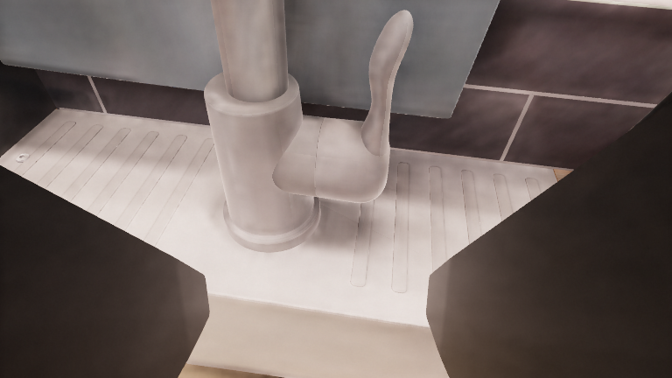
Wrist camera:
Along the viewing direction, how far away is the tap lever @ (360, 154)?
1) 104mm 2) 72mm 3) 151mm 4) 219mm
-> 3
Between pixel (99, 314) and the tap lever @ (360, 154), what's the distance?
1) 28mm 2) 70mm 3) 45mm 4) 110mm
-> 4
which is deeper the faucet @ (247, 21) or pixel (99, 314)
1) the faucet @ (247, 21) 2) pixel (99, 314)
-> 1
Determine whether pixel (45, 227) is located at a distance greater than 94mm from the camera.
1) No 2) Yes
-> 1
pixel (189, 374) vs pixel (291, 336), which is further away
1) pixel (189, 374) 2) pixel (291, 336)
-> 1
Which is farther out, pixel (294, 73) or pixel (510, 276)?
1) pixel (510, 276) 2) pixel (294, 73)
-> 2
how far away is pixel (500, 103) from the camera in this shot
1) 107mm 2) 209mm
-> 2
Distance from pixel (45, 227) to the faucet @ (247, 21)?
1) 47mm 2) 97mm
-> 2
